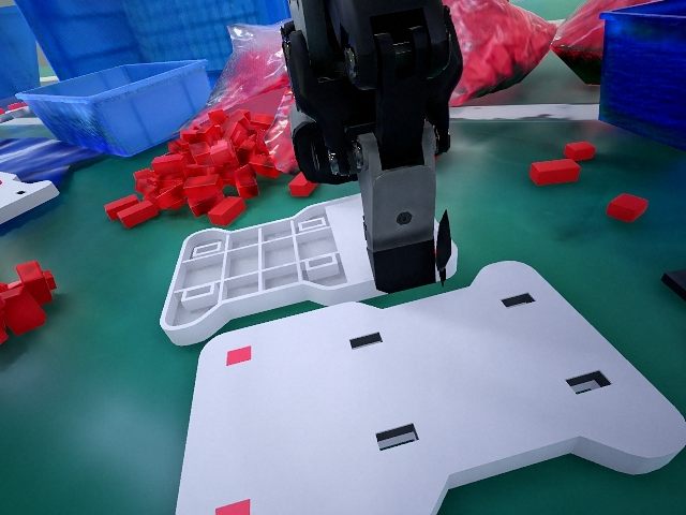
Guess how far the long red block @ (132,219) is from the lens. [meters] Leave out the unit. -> 0.226
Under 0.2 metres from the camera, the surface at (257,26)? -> nope
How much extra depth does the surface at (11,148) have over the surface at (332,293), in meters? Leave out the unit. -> 0.289
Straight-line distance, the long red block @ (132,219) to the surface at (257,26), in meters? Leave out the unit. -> 0.211
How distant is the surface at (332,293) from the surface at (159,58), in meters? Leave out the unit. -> 0.763
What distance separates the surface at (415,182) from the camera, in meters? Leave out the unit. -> 0.099
